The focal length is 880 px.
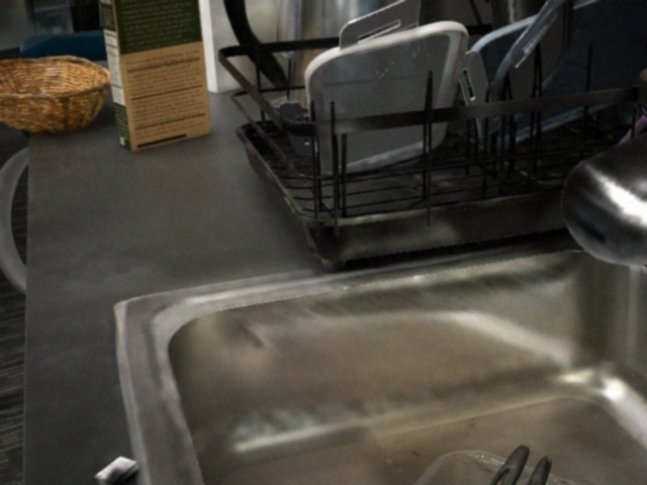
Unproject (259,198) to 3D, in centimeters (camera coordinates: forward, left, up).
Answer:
(82.9, 6.1, 4.2)

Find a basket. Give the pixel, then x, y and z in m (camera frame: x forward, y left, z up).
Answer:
[82,105], at (1.026, 0.282, 0.160)

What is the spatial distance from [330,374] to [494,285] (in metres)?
0.147

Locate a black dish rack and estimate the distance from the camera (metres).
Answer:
(429, 192), 0.630 metres

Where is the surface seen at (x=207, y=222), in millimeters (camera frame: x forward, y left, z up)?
(778, 103, 18)

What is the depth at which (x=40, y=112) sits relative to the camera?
1.018 m

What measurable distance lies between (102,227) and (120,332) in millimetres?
206

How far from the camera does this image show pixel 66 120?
3.398 ft

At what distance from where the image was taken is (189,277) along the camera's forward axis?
2.225 feet

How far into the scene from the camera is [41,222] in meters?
0.792

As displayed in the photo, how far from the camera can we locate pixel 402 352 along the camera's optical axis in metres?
0.693

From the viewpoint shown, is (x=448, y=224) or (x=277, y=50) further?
(x=277, y=50)

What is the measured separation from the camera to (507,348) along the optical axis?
72.4 centimetres

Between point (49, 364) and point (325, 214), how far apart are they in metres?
0.268

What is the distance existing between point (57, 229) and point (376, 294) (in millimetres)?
303

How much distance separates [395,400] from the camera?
0.706 m

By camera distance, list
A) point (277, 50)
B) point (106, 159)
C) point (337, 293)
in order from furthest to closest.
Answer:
point (106, 159)
point (277, 50)
point (337, 293)

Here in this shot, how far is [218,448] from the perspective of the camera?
66.5 centimetres
